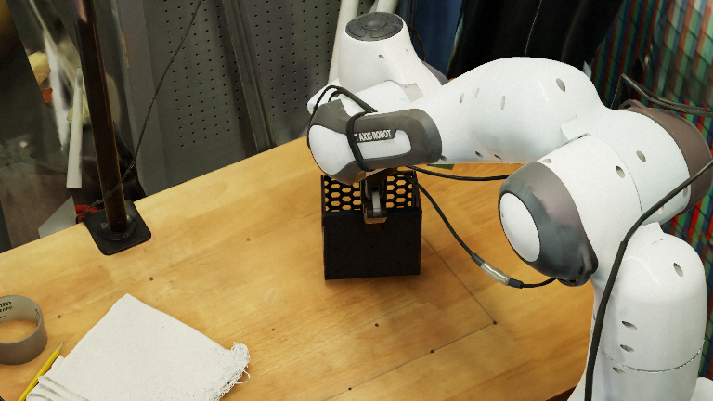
**How far is the yellow pencil at (42, 372) from where the picture was taken? Roughly is fine. Answer in a sentence.**
From the lens, the yellow pencil at (42, 372) is about 2.0m away.

**What's the z-distance of the spot at pixel (375, 132) from the camera? Roughly is fine. Answer in a sentence.**
The z-distance from the camera to the spot at pixel (375, 132) is 1.6m.

**How far are the tape roll at (10, 303) and the spot at pixel (269, 278) from each other? Roughly is fine. Answer in a sentence.**
The real-world distance between the tape roll at (10, 303) and the spot at pixel (269, 278) is approximately 0.4m.

